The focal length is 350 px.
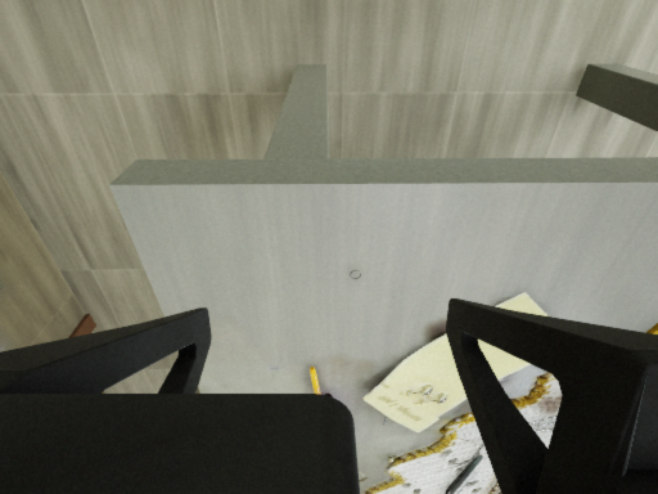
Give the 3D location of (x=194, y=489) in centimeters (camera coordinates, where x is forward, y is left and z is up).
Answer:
(3.9, 1.5, -2.7)

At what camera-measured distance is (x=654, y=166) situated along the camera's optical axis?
0.796ft

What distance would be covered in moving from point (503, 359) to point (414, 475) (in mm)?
254

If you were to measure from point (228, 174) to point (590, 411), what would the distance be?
0.717 ft

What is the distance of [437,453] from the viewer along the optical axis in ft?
1.427

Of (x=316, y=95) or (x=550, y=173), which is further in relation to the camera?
(x=316, y=95)

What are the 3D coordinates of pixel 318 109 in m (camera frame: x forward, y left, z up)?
(0.584, 0.018, 0.226)

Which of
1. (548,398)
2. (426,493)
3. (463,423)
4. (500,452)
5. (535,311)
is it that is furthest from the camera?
(426,493)

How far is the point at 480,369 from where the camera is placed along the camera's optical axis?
0.112m

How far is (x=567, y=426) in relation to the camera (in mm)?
70

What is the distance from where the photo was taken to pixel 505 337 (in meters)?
0.091

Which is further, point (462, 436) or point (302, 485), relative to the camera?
point (462, 436)

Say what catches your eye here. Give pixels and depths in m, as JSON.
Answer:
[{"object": "black tweezers", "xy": [456, 485], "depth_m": 0.476}, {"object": "yellow paper", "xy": [419, 394], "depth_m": 0.350}]

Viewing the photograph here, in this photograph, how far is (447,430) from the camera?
1.315 ft

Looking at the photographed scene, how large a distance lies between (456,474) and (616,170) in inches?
16.71

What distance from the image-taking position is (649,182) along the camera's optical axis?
0.223 metres

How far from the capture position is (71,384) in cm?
6.5

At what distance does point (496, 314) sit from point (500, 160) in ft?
0.628
